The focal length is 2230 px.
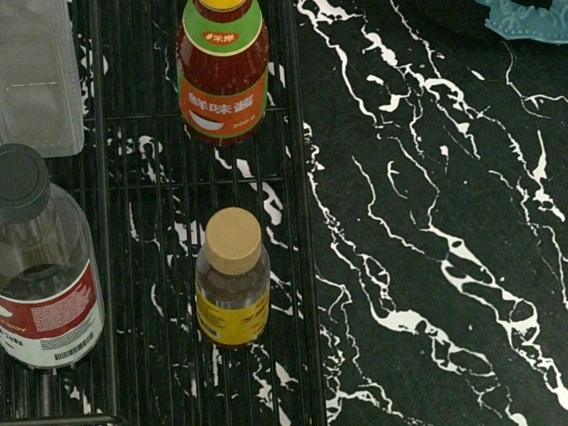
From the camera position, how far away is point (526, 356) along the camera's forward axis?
144.2 cm

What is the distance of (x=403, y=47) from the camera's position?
1.511 m

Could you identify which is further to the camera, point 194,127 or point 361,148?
point 361,148

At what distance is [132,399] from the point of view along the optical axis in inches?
56.15

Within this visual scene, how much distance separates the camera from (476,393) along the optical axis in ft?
4.702

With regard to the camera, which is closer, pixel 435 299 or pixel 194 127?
pixel 194 127

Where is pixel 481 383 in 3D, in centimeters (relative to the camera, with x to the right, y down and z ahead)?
(12.7, 11.0, 143.5)

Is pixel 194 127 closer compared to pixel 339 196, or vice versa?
pixel 194 127

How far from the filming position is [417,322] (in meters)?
1.448

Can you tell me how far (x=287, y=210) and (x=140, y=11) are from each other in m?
0.178

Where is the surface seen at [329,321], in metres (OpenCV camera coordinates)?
(0.029, 0.070, 1.446)

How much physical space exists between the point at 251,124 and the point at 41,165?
0.273 meters

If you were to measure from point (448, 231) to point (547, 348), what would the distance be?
0.332 ft

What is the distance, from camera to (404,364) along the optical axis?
1.438 metres

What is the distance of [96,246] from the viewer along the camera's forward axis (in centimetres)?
144.2

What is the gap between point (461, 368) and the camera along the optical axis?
1438 mm

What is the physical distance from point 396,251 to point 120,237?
0.181m
